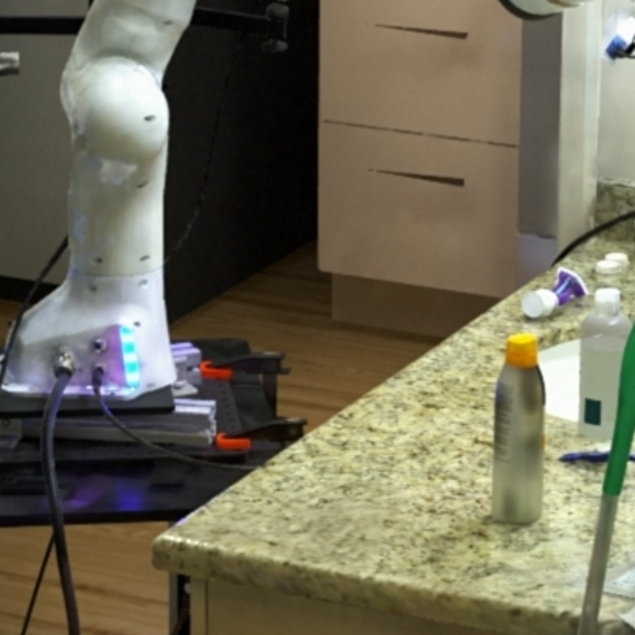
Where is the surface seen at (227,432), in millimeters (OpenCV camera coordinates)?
(-105, 134, 4648)

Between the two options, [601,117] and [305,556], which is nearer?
[305,556]

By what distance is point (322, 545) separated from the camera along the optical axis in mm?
4020

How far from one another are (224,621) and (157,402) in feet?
1.89

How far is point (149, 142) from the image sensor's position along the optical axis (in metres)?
4.48

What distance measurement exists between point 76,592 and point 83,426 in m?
1.56

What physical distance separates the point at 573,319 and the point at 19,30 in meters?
0.83

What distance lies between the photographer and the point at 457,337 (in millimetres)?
4660

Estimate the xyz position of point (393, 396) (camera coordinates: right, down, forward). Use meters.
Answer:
(0.085, 0.088, 4.458)

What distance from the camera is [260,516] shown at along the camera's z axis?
4.10 metres

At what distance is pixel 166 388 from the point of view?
4.64 metres

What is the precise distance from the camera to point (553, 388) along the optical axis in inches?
184.87

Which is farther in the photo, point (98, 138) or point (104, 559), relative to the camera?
point (104, 559)

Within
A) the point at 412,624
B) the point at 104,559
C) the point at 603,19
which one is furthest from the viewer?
the point at 104,559

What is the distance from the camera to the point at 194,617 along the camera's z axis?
13.397ft

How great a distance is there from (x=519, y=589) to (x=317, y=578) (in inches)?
8.04

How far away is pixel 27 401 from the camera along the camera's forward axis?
459.8 centimetres
